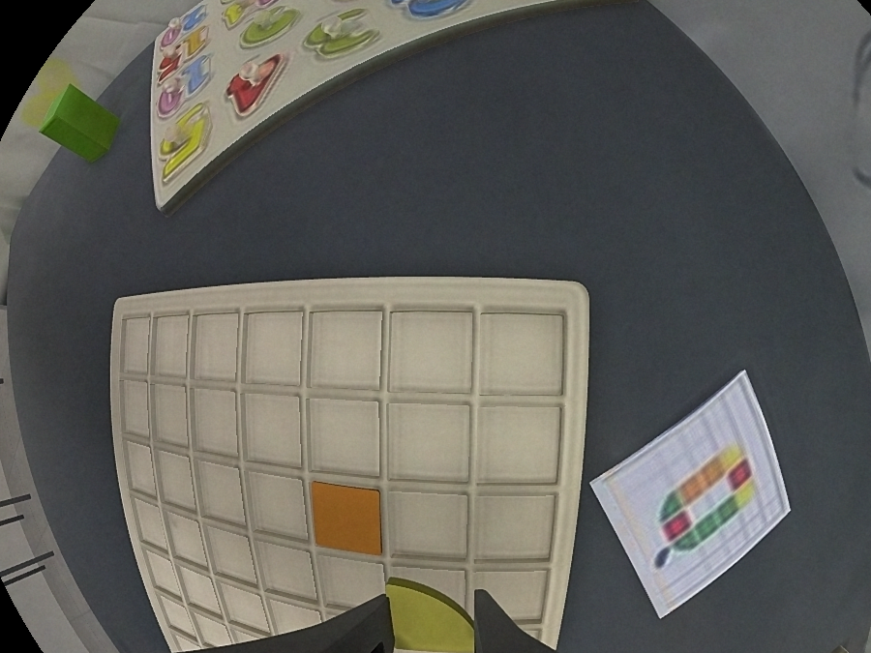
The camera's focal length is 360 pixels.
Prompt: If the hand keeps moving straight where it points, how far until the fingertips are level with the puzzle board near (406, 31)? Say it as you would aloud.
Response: Twenty-nine millimetres.

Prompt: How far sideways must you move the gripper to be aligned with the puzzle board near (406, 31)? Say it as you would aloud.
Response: Twenty millimetres left.

